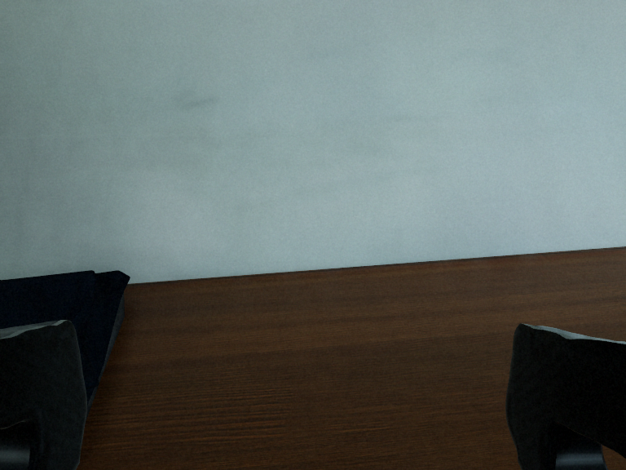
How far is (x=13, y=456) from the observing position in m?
0.074

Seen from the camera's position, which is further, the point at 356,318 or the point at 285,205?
the point at 285,205

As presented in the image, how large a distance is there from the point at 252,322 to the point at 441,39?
0.970ft

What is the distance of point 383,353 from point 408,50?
0.879 ft

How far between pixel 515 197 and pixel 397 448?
33.0 cm

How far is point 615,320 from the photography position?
0.510 metres

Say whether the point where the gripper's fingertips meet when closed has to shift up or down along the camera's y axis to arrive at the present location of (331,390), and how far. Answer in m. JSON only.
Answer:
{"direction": "down", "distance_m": 0.086}

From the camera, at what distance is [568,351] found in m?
0.067

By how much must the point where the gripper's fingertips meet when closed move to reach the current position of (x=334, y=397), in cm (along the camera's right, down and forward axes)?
(1.7, 8.9, 33.9)

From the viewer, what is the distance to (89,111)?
1.822 feet

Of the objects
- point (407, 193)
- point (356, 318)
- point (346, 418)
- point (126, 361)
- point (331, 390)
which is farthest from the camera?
point (407, 193)

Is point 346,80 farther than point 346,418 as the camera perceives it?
Yes

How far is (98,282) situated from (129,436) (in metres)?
0.201

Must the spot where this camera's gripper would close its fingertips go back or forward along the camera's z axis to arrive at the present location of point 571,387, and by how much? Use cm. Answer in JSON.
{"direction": "back", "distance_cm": 2.1}

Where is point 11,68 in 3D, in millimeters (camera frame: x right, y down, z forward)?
(-253, -139, 537)

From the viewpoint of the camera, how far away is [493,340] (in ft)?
1.600

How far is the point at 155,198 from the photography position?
587 millimetres

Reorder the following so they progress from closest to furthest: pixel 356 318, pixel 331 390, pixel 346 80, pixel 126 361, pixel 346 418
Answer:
pixel 346 418, pixel 331 390, pixel 126 361, pixel 356 318, pixel 346 80

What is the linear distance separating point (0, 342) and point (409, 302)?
505mm

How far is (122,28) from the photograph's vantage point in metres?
0.535

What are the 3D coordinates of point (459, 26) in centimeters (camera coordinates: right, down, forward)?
(12.8, -18.3, 56.2)

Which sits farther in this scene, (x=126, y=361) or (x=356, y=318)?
(x=356, y=318)

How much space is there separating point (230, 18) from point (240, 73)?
0.152ft

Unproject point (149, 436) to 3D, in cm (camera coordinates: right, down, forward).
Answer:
(-10.1, 12.4, 39.5)

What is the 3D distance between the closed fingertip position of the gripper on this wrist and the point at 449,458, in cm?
31.0

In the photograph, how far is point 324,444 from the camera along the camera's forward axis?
38.2 centimetres

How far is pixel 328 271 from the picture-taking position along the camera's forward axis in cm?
62.3
